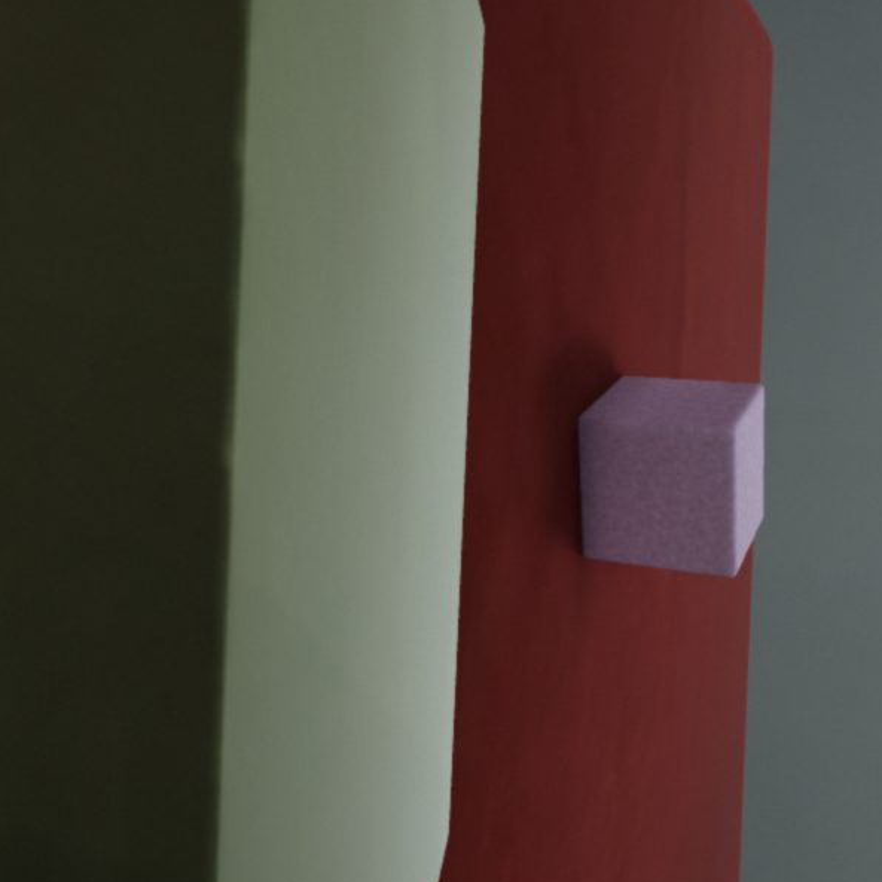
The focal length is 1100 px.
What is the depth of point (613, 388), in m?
0.44
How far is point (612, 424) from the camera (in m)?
0.41
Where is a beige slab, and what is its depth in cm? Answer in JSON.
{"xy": [265, 225], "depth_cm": 7.9}
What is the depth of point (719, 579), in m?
0.67
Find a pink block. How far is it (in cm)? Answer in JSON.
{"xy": [683, 458], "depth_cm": 39.6}
